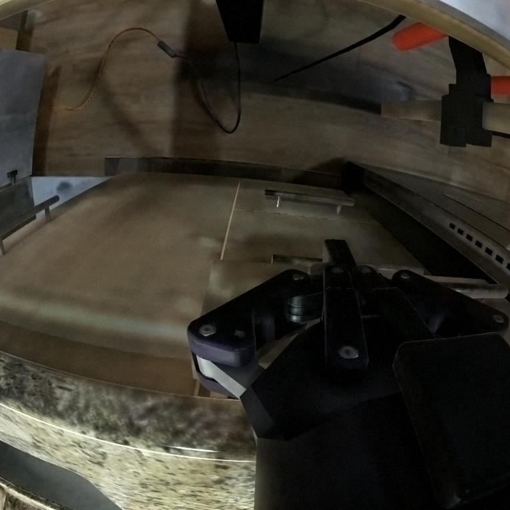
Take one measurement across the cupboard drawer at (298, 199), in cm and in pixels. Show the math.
Actual size: about 29.6 cm
Edge pixels: (237, 193), (361, 207)
Size in pixels = sqrt((361 - 237)^2 + (207 - 193)^2) = 125 px
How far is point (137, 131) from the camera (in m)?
0.79
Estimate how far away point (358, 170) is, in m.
0.75
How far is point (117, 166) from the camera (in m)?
0.80
